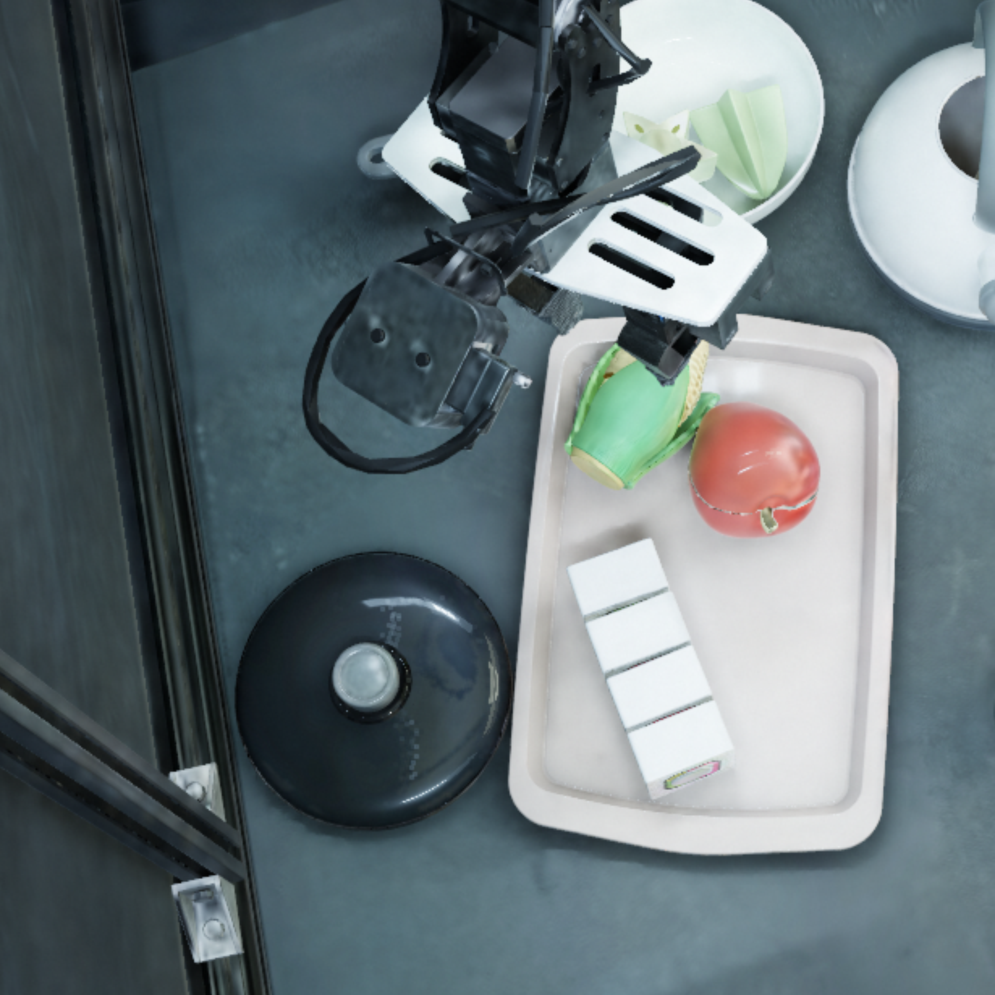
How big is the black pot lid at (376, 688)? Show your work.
Physical size ≈ 11.4 cm
Endpoints: (273, 791), (474, 591)
Size in the image = √((474 - 273)² + (791 - 591)²) = 284 px
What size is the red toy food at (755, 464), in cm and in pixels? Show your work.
Physical size ≈ 5.4 cm
Endpoints: (696, 436), (816, 493)
Size in the image = √((816 - 696)² + (493 - 436)²) = 133 px
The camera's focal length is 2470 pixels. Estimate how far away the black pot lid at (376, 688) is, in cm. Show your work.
Distance = focal length · physical size / size in the image = 2470 · 11.4 / 284 = 99.1 cm
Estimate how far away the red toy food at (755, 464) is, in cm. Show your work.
Distance = focal length · physical size / size in the image = 2470 · 5.4 / 133 = 100.3 cm
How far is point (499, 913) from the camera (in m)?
0.983
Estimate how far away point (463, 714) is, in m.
1.001
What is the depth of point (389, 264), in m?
0.855
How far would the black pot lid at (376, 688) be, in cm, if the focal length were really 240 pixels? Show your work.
Distance = focal length · physical size / size in the image = 240 · 11.4 / 284 = 9.6 cm
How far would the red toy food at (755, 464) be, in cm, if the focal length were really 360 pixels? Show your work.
Distance = focal length · physical size / size in the image = 360 · 5.4 / 133 = 14.6 cm
